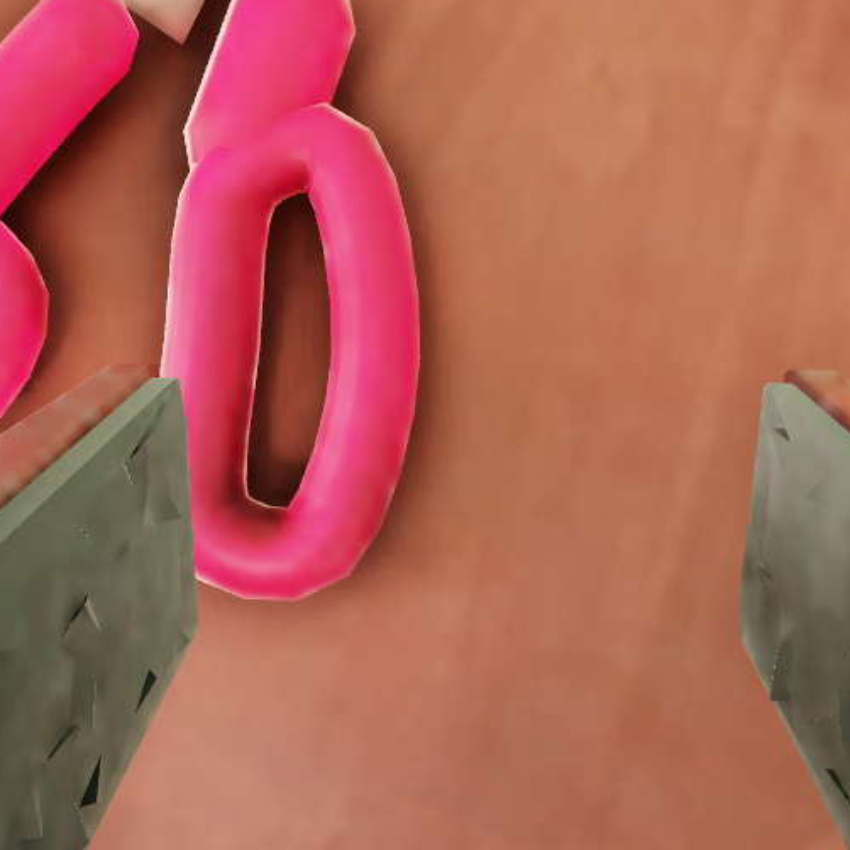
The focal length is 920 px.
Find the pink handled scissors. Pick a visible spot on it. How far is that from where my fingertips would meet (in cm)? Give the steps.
Where the fingertips would meet: at (468, 509), depth ≈ 8.0 cm
Pink handled scissors: at (214, 302), depth ≈ 12.8 cm
Forward = object depth - fingertip depth = 12.8 - 8.0 = 4.8 cm
Right of the fingertips ≈ -3.4 cm
Down from the fingertips ≈ -2.1 cm
Straight-line distance = √(forward² + right² + down²) = √(4.8² + (-3.4)² + (-2.1)²) = 6.2 cm
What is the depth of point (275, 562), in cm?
12.5
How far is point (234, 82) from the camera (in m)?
0.133
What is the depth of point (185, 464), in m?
0.077
